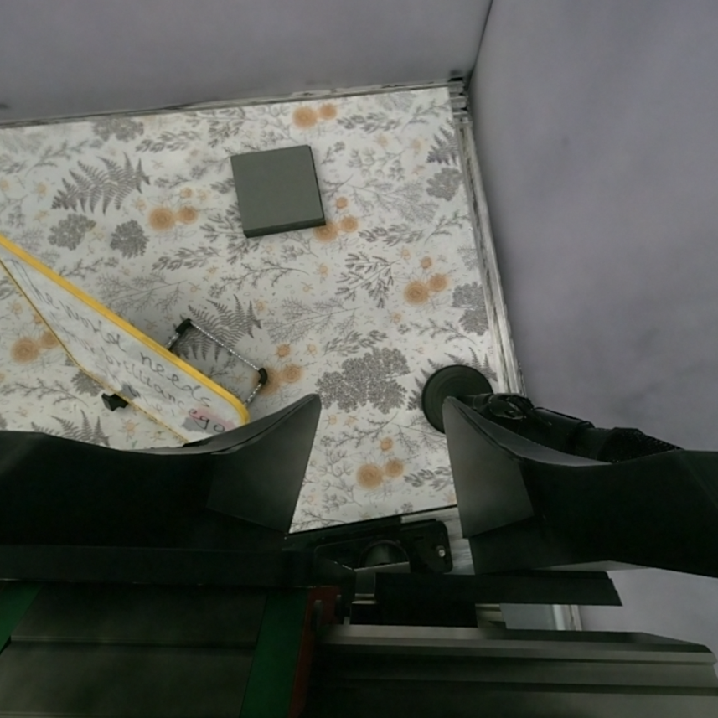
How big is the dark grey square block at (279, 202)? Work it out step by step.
Real span ~ 13.2 cm
Edge pixels: (270, 150), (285, 231)
Span in pixels = sqrt((285 - 270)**2 + (231 - 150)**2) = 82 px
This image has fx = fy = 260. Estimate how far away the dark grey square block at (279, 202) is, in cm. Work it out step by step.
Depth = focal length * real span / span in pixels = 260 * 13.2 / 82 = 41.9 cm
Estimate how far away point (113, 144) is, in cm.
42.0
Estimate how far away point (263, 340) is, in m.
0.41
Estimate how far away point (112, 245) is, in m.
0.41
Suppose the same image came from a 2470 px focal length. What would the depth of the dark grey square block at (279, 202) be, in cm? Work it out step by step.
Depth = focal length * real span / span in pixels = 2470 * 13.2 / 82 = 397.6 cm
